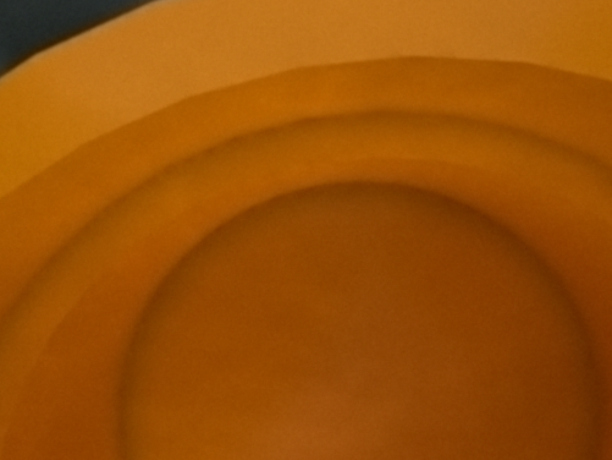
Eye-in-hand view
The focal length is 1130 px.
<question>Need depth of point <455, 229> from the camera. Use centimetres.</question>
<answer>9.6 centimeters</answer>
<question>Please compare point <93, 273> and point <28, 72> and say which is nearer to the camera.</question>
<answer>point <28, 72></answer>
<question>the camera and point <258, 31> more than 2 centimeters apart? Return a boolean.</question>
<answer>true</answer>
<question>Please give distance of point <392, 275> from point <93, 273>. Use centimetres.</question>
<answer>3.2 centimeters</answer>
<question>Give me the range from the camera to point <99, 215>. Use centimetres.</question>
<answer>7.0 centimeters</answer>
